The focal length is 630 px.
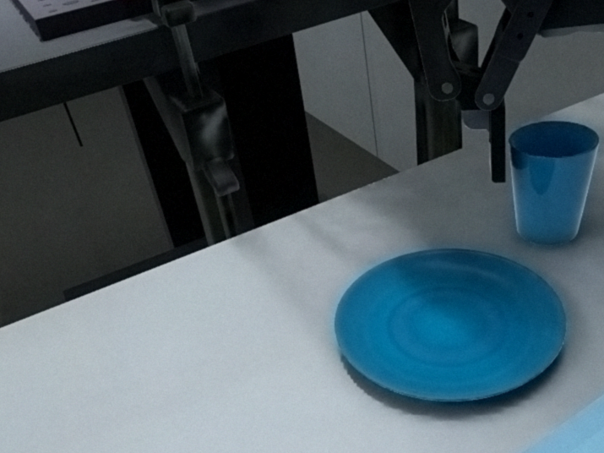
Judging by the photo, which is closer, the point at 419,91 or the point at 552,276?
the point at 552,276

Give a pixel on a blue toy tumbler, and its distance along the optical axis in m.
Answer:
(568, 161), 0.287 m

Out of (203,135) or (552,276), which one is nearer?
(552,276)

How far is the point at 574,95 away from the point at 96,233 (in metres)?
1.265

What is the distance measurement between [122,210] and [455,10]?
1.567 m

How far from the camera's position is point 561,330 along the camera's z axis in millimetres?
255

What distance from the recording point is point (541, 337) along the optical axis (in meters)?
0.259

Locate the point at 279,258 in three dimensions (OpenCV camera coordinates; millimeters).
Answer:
(-12, 18, 350)

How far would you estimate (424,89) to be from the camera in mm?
468

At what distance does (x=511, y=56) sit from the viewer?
264 millimetres

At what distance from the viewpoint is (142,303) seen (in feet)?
1.098

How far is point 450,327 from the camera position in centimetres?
27.5

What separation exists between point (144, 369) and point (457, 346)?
14.2 cm

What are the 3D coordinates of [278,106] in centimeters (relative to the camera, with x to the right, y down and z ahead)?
(-2.0, -10.5, 56.1)

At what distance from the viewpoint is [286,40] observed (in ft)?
1.767

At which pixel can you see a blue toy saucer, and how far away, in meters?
(456, 313), 0.282 meters

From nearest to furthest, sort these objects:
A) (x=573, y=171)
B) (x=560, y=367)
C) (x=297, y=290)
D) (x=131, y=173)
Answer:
(x=560, y=367), (x=573, y=171), (x=297, y=290), (x=131, y=173)

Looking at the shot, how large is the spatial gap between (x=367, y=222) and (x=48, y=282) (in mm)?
1407

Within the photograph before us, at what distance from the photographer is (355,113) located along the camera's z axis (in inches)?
75.47
